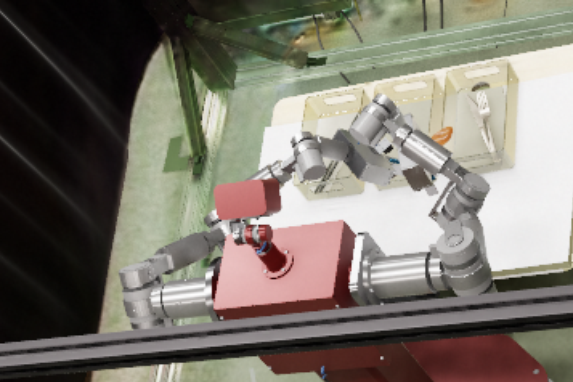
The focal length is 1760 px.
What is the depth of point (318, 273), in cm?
340.3
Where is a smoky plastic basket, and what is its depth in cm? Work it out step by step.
Pixel: (496, 85)
Edge pixels: (443, 113), (516, 117)
Size in the image = √((516 − 443)² + (117 − 113)²) = 73 px
True size ≈ 17.1 cm
Distance = focal length × true size ÷ size in the image = 1760 × 17.1 ÷ 73 = 412.3 cm
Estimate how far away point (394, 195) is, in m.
4.10
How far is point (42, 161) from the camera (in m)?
5.08
